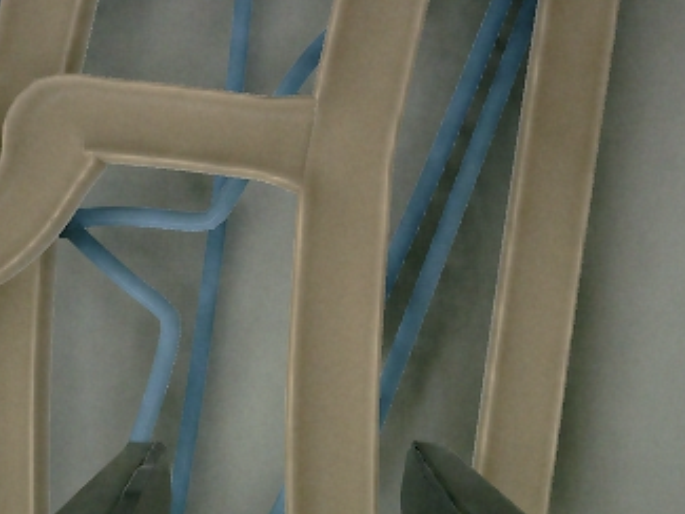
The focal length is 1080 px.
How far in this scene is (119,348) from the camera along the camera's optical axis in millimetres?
230

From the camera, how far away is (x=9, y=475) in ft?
0.649

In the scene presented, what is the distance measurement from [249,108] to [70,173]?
32 mm

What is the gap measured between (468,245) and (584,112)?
0.037m

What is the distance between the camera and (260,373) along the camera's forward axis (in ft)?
0.733

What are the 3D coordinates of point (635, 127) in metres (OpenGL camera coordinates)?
(0.057, 0.025, -0.213)

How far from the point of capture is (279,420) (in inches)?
8.74

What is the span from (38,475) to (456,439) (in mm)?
80

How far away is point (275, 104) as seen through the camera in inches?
7.17

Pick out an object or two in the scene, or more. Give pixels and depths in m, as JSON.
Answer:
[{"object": "blue hanger", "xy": [201, 346], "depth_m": 0.222}, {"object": "beige hanger", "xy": [334, 422], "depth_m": 0.184}]

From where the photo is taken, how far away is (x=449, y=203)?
0.685 ft

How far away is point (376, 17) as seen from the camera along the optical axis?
0.185 metres

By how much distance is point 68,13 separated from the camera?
0.199 meters

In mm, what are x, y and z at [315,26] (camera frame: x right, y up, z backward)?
(-6, 48, -226)

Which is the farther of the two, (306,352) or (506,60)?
(506,60)

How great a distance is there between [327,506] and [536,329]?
1.93 inches

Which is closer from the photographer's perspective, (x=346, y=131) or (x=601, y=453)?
(x=346, y=131)

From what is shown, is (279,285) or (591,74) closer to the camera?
(591,74)
